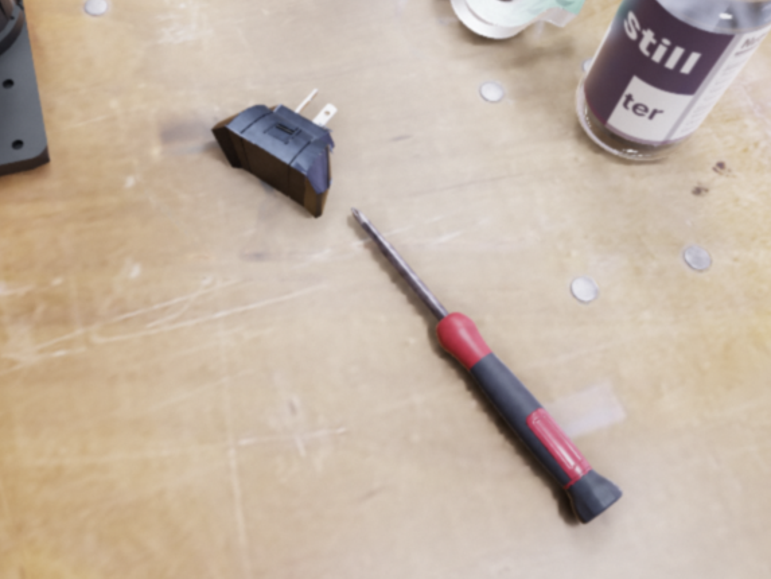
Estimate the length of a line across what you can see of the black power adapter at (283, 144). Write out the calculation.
Actual size ~ 5.8 cm
Opposite edges: (262, 180), (317, 90)
Apparent size = sqrt((317 - 262)**2 + (180 - 90)**2) = 105 px
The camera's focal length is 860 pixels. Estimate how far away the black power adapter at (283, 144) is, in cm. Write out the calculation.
Depth = focal length * actual size / apparent size = 860 * 5.8 / 105 = 47.5 cm
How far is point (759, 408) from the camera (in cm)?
40.8
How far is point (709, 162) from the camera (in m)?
0.47
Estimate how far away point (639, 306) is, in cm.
42.9
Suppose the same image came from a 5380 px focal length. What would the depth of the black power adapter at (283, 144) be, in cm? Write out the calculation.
Depth = focal length * actual size / apparent size = 5380 * 5.8 / 105 = 297.2 cm
